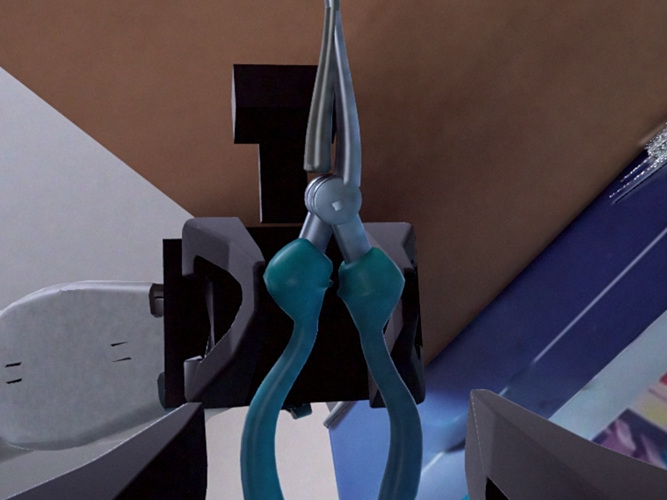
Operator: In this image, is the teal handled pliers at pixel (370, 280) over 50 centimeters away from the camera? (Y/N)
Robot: N
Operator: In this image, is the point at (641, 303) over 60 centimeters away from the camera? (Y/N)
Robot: N
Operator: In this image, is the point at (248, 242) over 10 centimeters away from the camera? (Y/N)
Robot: Y
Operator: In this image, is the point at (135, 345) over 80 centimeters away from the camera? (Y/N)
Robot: N
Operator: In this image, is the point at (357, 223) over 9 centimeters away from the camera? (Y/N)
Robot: Y
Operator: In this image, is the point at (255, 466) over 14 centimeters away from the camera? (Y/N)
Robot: Y
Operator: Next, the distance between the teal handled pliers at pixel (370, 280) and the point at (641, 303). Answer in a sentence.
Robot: The teal handled pliers at pixel (370, 280) and the point at (641, 303) are 31.2 centimeters apart.
